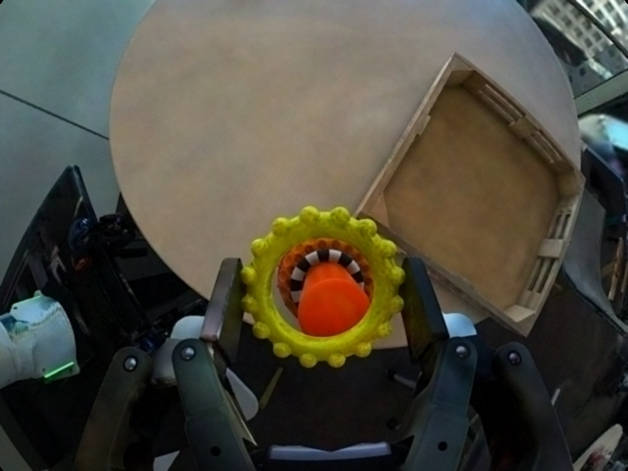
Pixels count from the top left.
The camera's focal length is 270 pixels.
What's the approach distance from the fingertips to the wooden tray @ (481,179) (centimeters)?
Roughly 22.0 cm.
Say whether the wooden tray @ (481,179) is left of the gripper. Write 1 for yes and 0 for no.
0
